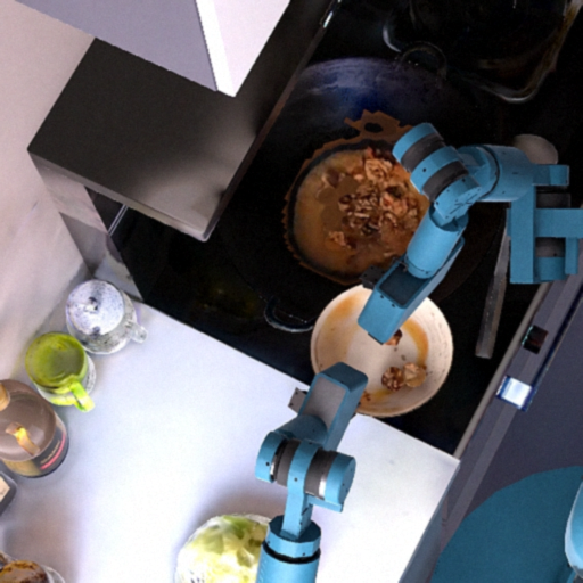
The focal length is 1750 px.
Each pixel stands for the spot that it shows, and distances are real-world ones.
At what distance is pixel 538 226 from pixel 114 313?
2.029ft

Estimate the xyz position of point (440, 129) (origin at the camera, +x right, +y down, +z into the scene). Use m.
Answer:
(0.210, -0.229, 2.466)

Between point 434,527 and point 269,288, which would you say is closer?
point 269,288

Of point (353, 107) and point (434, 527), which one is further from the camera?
point (434, 527)

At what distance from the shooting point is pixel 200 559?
7.724ft

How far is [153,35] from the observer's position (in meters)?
1.581

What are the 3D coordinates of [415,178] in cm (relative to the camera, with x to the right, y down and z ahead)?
(14.1, -12.9, 198.8)

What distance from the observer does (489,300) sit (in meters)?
2.484

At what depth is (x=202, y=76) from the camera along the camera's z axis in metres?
1.612

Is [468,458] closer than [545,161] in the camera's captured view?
No

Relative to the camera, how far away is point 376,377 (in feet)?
7.498

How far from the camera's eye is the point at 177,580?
237.1 cm

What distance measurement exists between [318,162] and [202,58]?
944 mm

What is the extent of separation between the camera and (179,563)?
7.783 ft

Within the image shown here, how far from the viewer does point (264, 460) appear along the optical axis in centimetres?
193.8

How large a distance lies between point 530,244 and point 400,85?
0.383 m

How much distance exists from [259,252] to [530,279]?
0.415 metres

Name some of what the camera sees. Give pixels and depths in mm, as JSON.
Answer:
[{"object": "green lidded jar", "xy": [50, 358], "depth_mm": 2421}, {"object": "black stove knob", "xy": [532, 337], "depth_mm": 2573}, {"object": "sauce bottle", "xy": [23, 427], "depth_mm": 2292}, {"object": "long metal ladle", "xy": [498, 290], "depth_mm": 2499}]
